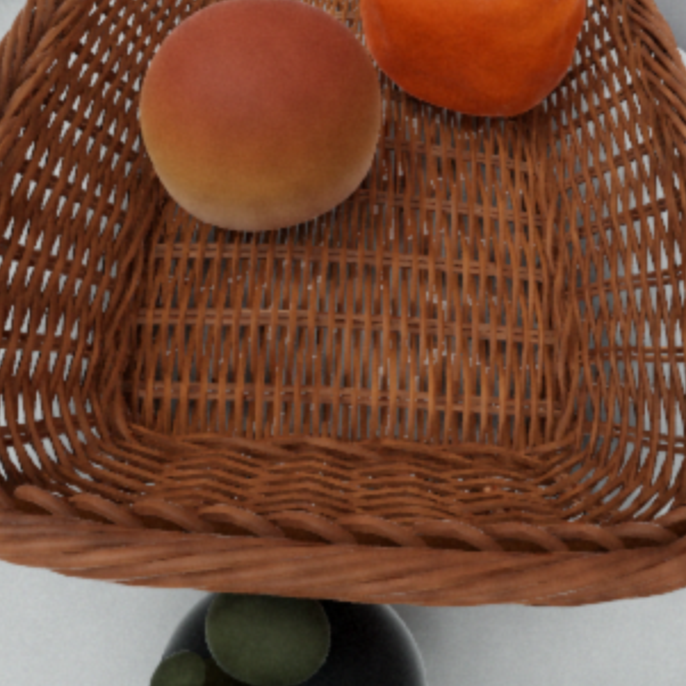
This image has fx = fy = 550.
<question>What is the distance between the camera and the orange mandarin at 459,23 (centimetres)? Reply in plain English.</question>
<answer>Estimated at 13.7 cm.</answer>
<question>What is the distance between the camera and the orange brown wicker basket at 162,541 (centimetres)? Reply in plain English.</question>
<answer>Estimated at 8.3 cm.</answer>
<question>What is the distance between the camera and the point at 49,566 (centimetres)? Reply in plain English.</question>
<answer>Estimated at 7.9 cm.</answer>
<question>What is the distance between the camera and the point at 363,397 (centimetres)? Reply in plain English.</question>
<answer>Estimated at 14.8 cm.</answer>
